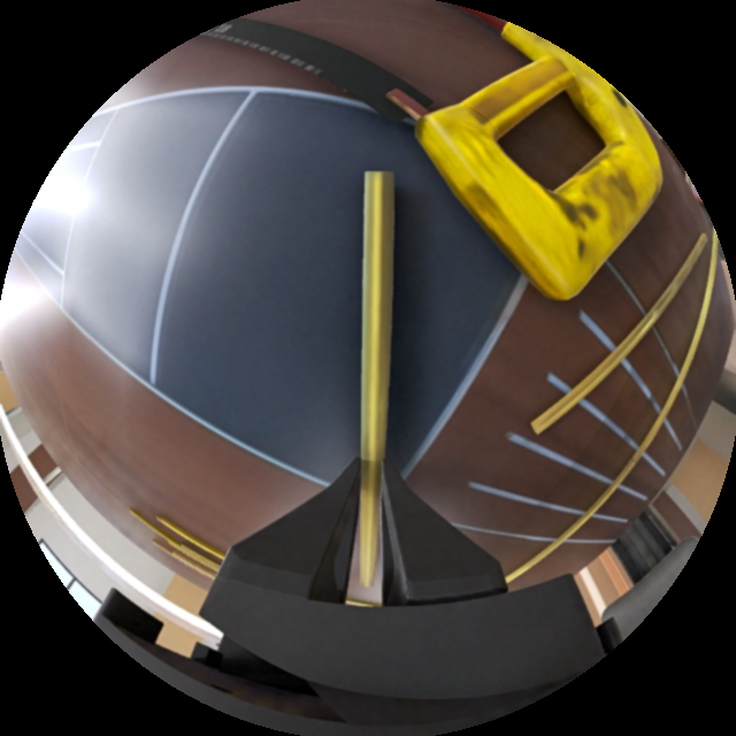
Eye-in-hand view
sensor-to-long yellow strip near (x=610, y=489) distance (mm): 122
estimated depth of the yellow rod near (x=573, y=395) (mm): 98
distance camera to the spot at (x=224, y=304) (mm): 97
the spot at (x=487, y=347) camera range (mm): 98
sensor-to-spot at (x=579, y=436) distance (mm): 110
